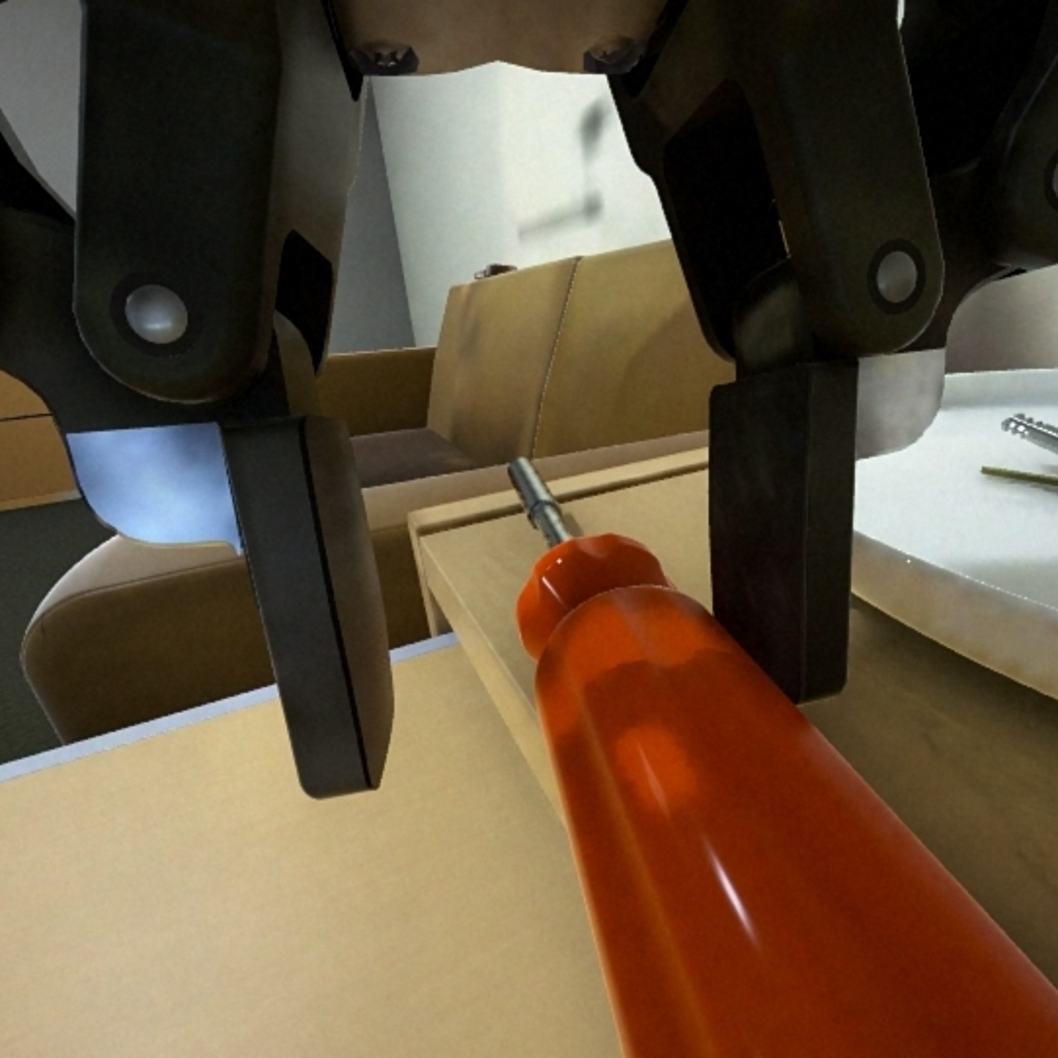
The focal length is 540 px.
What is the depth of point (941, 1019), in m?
0.03
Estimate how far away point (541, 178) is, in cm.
152.1
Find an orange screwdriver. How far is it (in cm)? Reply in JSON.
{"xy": [871, 1033], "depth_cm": 2.9}
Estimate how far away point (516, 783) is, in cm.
12.9
